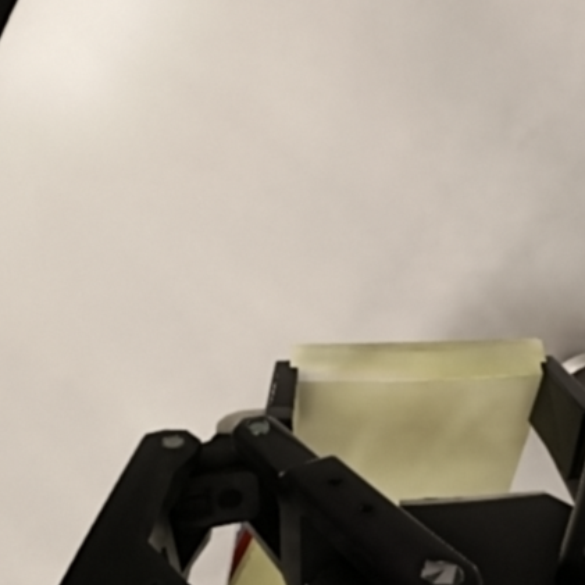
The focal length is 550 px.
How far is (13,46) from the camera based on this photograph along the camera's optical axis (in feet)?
0.843

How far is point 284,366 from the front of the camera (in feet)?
0.506

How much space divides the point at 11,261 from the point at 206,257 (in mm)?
125

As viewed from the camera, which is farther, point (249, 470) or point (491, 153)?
point (491, 153)

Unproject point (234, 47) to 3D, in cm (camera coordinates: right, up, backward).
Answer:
(-3.0, 12.3, -25.4)

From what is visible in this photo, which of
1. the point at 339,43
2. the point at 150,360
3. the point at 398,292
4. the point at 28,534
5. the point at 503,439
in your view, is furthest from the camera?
the point at 28,534

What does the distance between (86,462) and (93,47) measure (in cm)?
27.2

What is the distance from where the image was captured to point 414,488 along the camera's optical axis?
0.564 ft

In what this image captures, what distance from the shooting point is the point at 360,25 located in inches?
9.68

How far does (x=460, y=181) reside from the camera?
0.271 m

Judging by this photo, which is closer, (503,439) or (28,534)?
(503,439)

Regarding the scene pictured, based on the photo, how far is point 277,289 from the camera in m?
0.300

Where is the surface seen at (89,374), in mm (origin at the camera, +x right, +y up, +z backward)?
(-130, -52, -329)

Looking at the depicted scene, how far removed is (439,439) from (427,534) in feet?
0.289

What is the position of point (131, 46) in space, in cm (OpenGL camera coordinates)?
(-8.4, 12.8, -25.6)

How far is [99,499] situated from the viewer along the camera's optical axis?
370 millimetres

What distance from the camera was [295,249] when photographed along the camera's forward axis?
0.291 meters

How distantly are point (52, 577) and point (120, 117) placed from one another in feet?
1.314

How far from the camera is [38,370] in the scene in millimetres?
332

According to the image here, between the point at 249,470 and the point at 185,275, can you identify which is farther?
the point at 185,275

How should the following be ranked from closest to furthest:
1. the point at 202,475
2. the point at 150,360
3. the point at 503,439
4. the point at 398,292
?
1. the point at 202,475
2. the point at 503,439
3. the point at 398,292
4. the point at 150,360

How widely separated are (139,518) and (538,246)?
261mm

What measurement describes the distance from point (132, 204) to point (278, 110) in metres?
0.094
